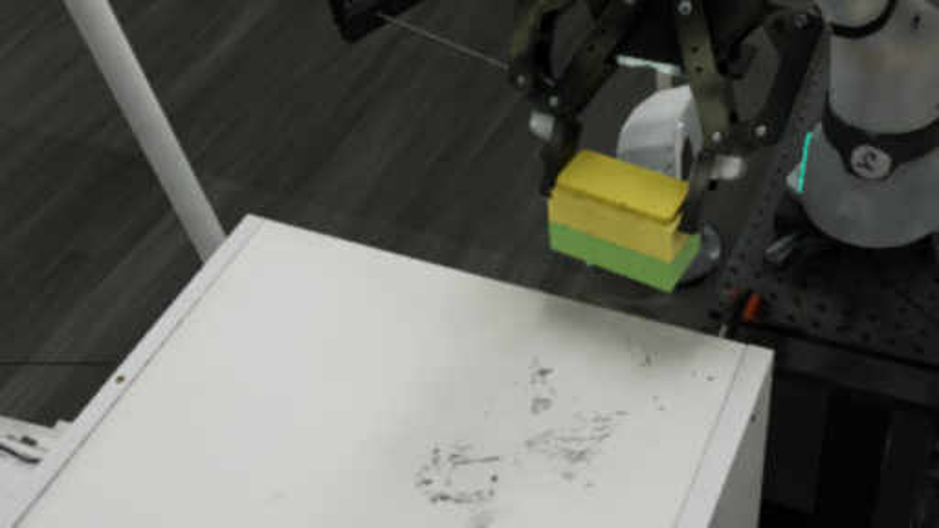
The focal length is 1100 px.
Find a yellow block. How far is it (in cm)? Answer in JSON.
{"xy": [651, 208], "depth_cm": 49.0}
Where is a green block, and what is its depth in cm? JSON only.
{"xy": [598, 248], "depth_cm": 51.9}
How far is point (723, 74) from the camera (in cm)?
49.5
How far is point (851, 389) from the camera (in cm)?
111.7
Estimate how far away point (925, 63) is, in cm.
101.4
